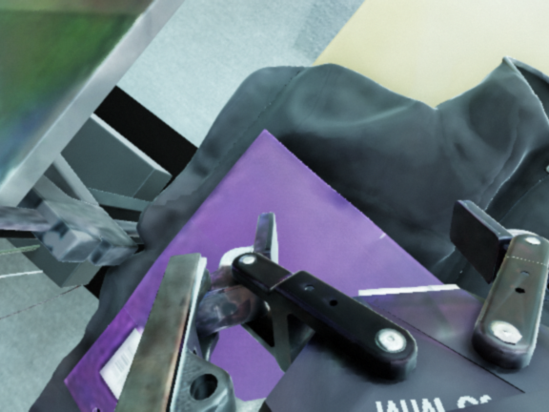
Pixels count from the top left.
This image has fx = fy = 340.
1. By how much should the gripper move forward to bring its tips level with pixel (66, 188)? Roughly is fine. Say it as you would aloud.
Four inches
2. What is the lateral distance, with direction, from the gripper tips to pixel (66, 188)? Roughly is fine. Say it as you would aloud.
Left by eight inches
